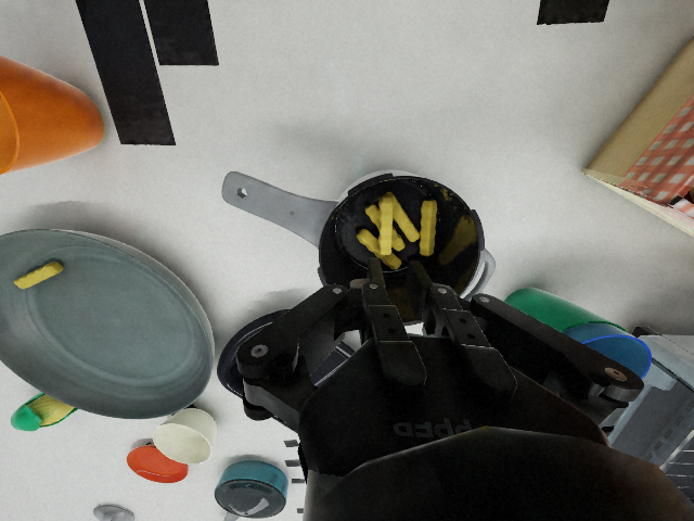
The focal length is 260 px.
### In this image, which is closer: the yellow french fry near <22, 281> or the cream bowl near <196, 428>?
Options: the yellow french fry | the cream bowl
the yellow french fry

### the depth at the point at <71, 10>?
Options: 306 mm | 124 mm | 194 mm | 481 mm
194 mm

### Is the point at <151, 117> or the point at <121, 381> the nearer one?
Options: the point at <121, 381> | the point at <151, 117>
the point at <151, 117>

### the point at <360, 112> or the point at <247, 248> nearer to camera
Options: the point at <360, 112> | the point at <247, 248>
the point at <360, 112>

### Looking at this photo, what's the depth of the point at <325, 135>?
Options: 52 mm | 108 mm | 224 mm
224 mm

